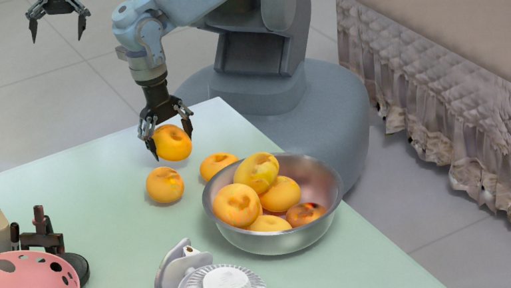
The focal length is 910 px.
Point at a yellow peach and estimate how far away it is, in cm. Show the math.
Location: (168, 143)
Endpoints: (167, 124), (177, 161)
Size in pixels = √((177 - 167)² + (161 - 124)²) = 38 px
Actual size ≈ 8.6 cm
Depth = focal length · actual size / size in pixels = 910 · 8.6 / 38 = 205.9 cm
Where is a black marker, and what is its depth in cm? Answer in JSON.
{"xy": [13, 231], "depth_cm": 161.5}
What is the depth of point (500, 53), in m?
2.162
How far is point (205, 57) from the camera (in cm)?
332.7
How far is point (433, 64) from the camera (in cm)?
236.4
